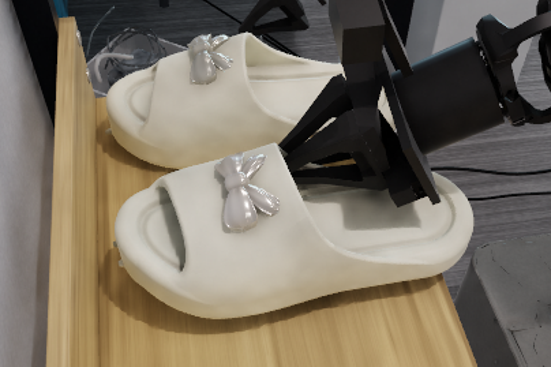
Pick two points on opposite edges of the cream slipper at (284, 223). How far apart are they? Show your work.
Actual size ≈ 23.6 cm
Opposite edges: (118, 260), (457, 186)
Apparent size = √((457 - 118)² + (260 - 186)²) = 347 px
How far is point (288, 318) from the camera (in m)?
0.46
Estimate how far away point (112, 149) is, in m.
0.55
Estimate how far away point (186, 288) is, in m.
0.41
